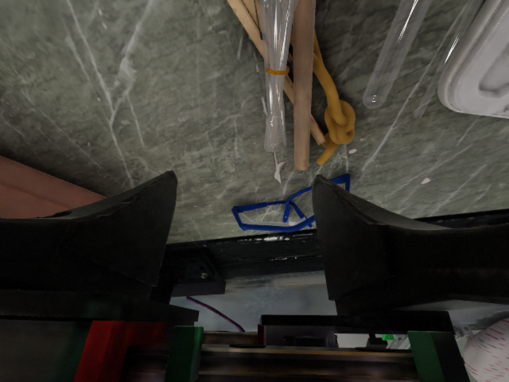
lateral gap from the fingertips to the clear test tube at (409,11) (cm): right by 10.9
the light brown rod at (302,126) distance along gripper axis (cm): 7.0
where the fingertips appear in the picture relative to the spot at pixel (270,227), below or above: above
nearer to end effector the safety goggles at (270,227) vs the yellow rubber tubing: yellow rubber tubing
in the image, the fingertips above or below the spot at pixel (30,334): above
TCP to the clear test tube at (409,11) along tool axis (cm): 10.1
